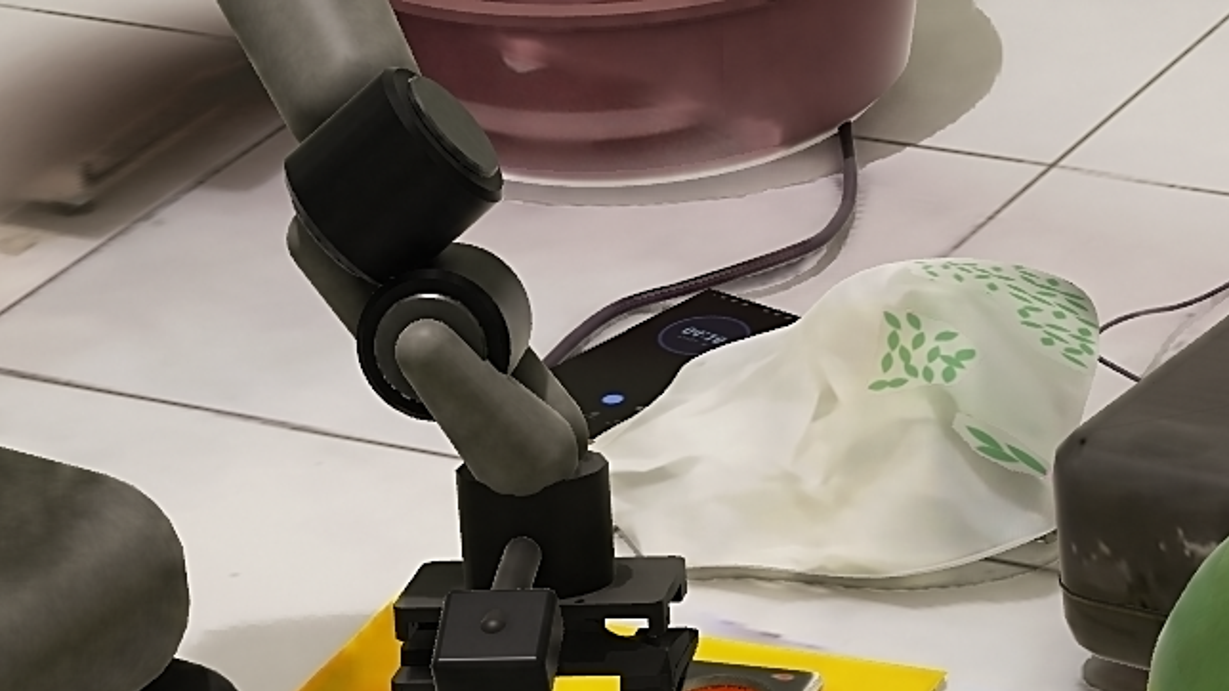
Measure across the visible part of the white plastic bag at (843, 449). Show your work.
Physical span: about 12.9 cm
Endpoints: (843, 281), (843, 575)
Span in the image = 575 - 281 = 294 px
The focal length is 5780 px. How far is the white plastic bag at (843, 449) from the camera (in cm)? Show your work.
Depth = focal length * physical span / span in the image = 5780 * 12.9 / 294 = 253.6 cm
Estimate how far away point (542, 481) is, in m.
2.130
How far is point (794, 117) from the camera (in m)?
2.909
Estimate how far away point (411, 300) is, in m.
2.115
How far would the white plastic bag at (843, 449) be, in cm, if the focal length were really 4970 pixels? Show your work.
Depth = focal length * physical span / span in the image = 4970 * 12.9 / 294 = 218.1 cm
